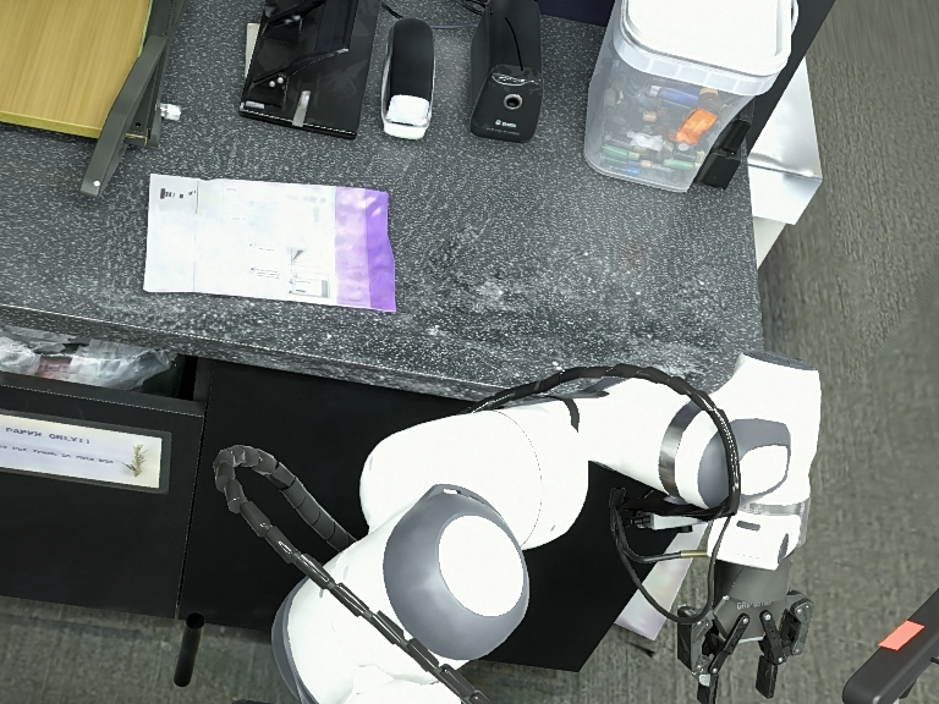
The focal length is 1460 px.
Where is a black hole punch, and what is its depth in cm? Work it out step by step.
Location: (312, 56)
Edges: (246, 48), (369, 71)
Apparent size = √((369 − 246)² + (71 − 48)²) = 125 px
Actual size ≈ 15.4 cm
Distance = focal length × actual size ÷ apparent size = 1460 × 15.4 ÷ 125 = 179.9 cm
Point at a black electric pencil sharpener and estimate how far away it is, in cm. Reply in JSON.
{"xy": [498, 60], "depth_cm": 175.6}
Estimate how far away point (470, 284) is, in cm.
168.2
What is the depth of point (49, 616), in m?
2.245
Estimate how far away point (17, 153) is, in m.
1.645
